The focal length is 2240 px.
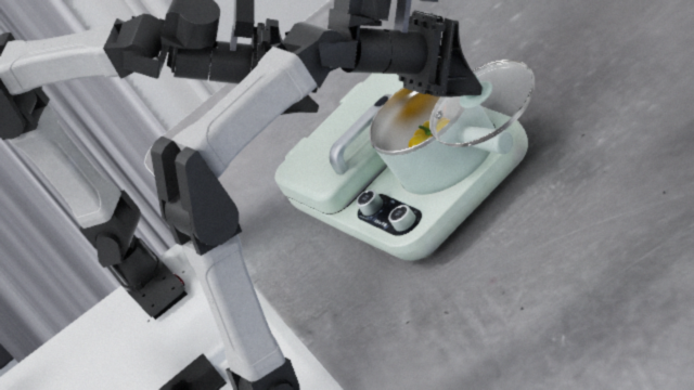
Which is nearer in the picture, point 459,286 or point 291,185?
point 459,286

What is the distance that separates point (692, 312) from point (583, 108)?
515 mm

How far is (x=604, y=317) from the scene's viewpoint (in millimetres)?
2832

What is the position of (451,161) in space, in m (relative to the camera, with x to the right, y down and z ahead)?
(0.145, -0.046, 3.095)

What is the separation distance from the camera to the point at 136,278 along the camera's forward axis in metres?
3.402

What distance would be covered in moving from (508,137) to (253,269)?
0.512m

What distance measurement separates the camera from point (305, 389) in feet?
10.026

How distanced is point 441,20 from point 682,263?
17.17 inches

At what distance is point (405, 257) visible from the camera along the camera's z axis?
309.8 cm

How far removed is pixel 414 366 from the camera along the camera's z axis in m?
2.967

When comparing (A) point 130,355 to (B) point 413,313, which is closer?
(B) point 413,313

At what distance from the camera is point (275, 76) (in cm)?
275.1

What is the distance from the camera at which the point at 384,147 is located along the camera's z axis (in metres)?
3.172

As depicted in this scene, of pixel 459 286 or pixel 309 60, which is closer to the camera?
pixel 309 60

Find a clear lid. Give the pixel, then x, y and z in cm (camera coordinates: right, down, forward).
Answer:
(477,126), at (17.0, -9.0, 291.6)

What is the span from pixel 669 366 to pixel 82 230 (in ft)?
3.362

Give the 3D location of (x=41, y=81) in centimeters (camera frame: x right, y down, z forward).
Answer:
(-43.0, -16.0, 315.5)

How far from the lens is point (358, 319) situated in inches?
122.46
